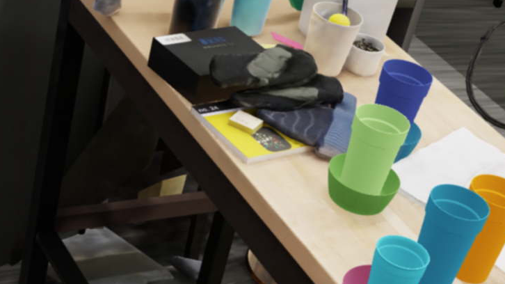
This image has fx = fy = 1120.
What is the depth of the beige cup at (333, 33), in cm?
214.5
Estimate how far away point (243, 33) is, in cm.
208.6
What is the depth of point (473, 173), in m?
1.98
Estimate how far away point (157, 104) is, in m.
2.04
